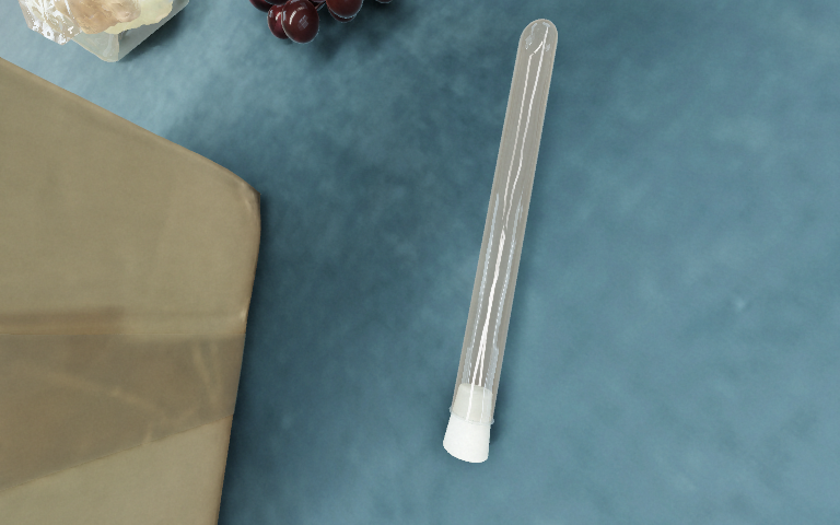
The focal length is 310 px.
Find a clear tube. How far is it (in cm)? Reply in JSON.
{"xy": [521, 102], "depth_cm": 14.5}
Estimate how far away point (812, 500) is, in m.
0.116
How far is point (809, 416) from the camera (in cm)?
12.0
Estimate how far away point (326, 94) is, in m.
0.195
